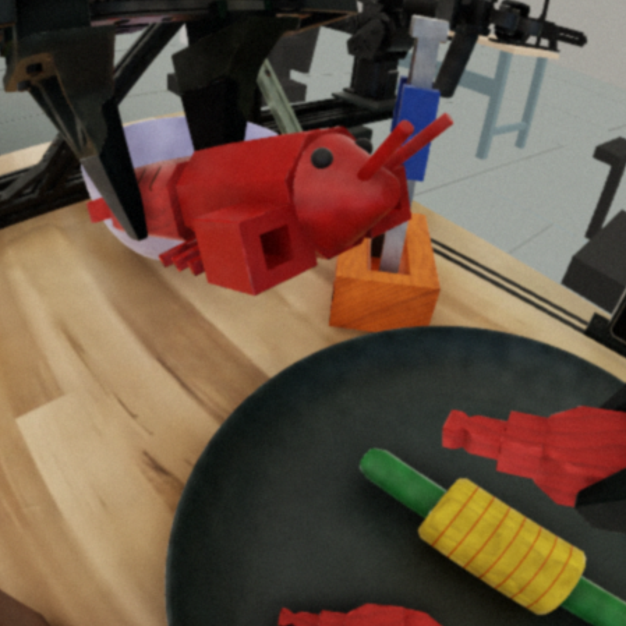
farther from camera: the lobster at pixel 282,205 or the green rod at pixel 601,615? the green rod
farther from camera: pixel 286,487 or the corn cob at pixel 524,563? pixel 286,487
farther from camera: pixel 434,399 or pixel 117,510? pixel 434,399
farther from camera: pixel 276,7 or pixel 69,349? pixel 69,349
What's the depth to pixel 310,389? 22.3 cm
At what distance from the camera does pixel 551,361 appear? 23.7 cm
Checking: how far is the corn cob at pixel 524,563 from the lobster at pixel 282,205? 15.4 cm
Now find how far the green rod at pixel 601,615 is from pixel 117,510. 20.6 cm
